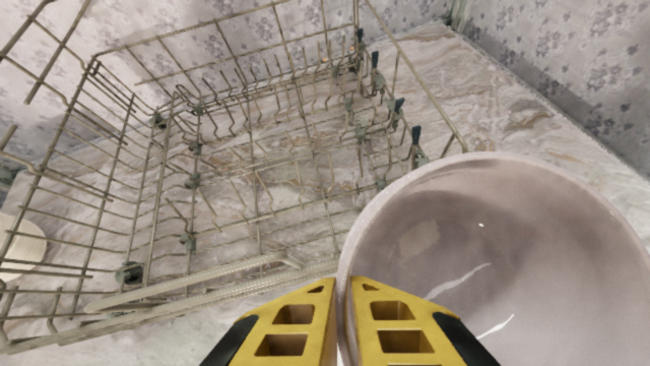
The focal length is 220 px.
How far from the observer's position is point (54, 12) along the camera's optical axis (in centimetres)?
36.7

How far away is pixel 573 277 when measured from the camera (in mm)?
100

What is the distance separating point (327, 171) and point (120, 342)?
401 mm

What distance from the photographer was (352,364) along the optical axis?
0.08 metres

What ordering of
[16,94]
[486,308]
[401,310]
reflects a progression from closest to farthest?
[401,310] → [486,308] → [16,94]

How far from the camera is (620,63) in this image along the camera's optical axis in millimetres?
355

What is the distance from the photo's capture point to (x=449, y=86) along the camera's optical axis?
0.46 m

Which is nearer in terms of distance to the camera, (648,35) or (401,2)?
(648,35)

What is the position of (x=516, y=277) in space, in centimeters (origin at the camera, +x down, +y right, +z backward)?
(5.0, 10.2, -11.8)

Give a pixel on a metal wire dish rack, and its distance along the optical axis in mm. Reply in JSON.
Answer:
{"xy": [126, 304], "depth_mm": 164}

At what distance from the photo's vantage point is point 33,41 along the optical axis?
38.6cm

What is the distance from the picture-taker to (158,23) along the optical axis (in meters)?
0.42

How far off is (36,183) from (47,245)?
0.846ft

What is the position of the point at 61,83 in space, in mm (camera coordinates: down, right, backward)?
(-200, -531, -447)

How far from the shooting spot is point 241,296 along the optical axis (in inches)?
9.18

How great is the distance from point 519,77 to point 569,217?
23.25 inches

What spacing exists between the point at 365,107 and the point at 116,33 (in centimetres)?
49.0

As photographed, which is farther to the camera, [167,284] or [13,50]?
[13,50]
